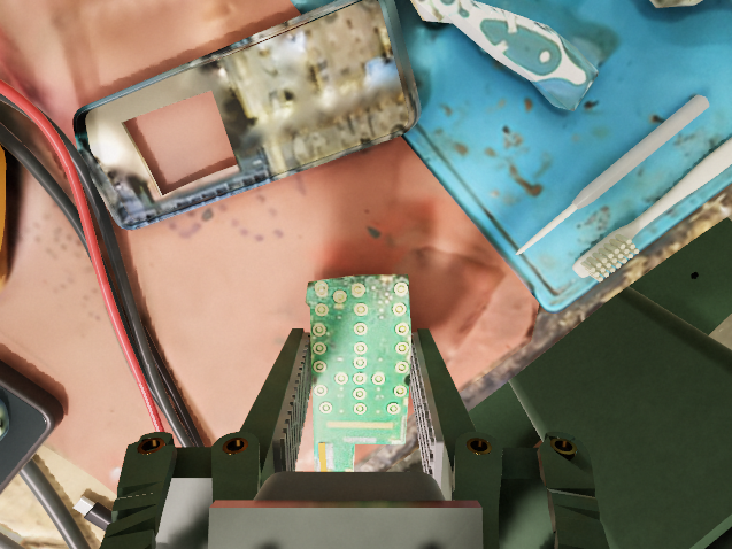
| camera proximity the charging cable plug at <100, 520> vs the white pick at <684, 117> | the white pick |
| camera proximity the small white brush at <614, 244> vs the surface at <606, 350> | the small white brush at <614, 244> |
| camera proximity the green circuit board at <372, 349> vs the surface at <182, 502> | the surface at <182, 502> |
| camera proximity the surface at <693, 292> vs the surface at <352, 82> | the surface at <352, 82> |
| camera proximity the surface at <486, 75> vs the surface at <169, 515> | the surface at <169, 515> |
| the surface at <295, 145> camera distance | 18.2 cm |
